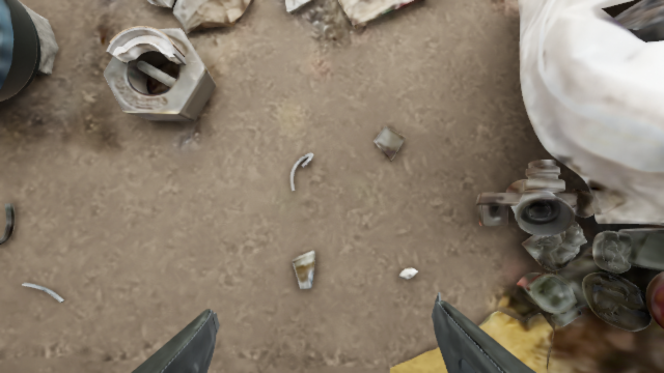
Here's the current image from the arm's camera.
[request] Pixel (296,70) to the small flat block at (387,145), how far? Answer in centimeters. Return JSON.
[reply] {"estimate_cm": 22.7}
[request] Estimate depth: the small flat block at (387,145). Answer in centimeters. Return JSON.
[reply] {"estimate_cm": 40.2}
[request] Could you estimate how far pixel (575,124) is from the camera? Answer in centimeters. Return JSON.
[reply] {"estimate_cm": 24.2}
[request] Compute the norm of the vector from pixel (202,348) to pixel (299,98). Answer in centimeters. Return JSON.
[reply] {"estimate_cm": 40.4}
